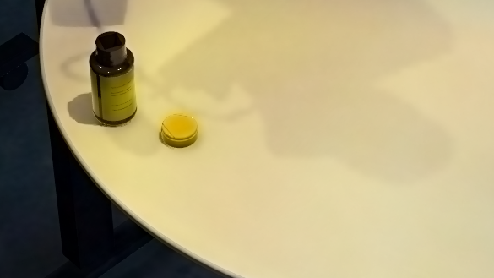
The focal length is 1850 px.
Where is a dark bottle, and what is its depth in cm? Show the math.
Position in the image: (106, 89)
Opposite edges: (90, 79), (135, 77)
Apparent span = √((135 - 90)² + (79 - 77)²) = 45 px
Physical span ≈ 4.9 cm
Distance = focal length × physical span / apparent span = 1850 × 4.9 / 45 = 201.4 cm
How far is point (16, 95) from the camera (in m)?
3.67
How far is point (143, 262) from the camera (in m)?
3.32
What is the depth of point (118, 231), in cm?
325.2
